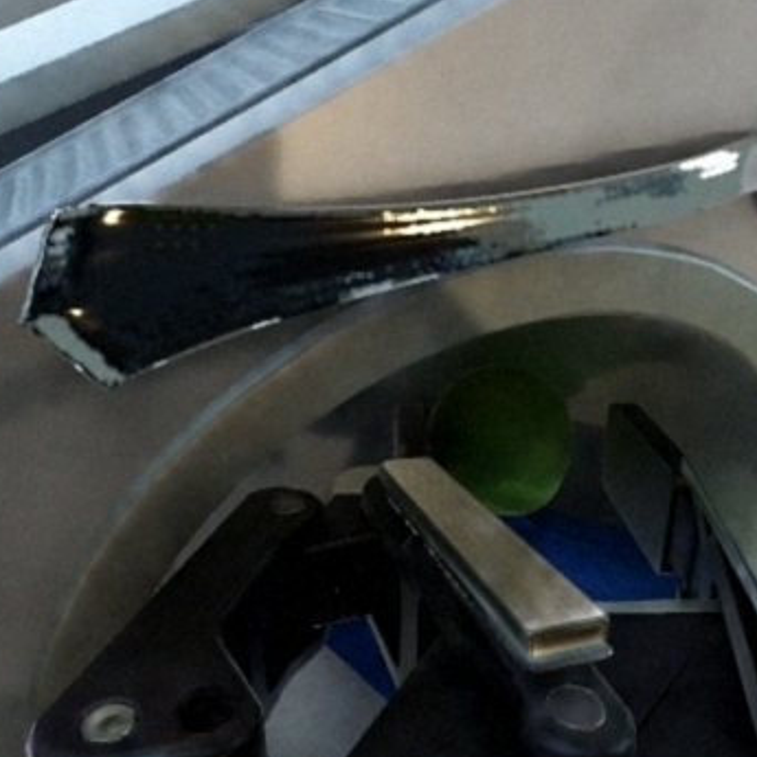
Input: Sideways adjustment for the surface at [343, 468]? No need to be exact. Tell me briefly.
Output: For the surface at [343, 468]: 4 cm to the left.
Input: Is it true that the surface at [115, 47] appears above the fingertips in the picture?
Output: Yes.
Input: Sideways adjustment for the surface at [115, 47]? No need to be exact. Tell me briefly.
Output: For the surface at [115, 47]: 9 cm to the left.
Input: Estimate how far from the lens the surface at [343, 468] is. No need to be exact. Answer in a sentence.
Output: I'd say 19 cm.
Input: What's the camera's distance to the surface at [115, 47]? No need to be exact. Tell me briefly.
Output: Roughly 16 cm.
